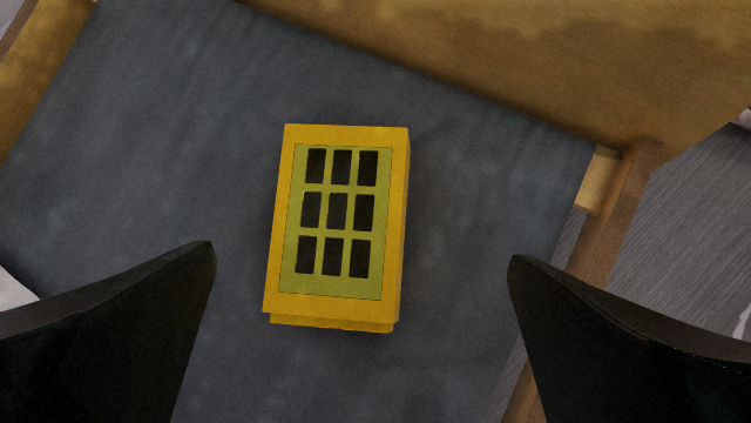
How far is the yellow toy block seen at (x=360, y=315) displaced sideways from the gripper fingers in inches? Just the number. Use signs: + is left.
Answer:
0.2
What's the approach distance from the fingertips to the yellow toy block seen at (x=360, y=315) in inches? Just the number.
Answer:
0.9
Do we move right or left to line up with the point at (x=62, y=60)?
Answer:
left
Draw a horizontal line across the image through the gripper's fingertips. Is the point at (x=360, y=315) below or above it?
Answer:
below
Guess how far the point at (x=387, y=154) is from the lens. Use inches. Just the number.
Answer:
9.3
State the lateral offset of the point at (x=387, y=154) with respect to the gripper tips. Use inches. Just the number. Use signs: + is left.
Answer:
-0.3
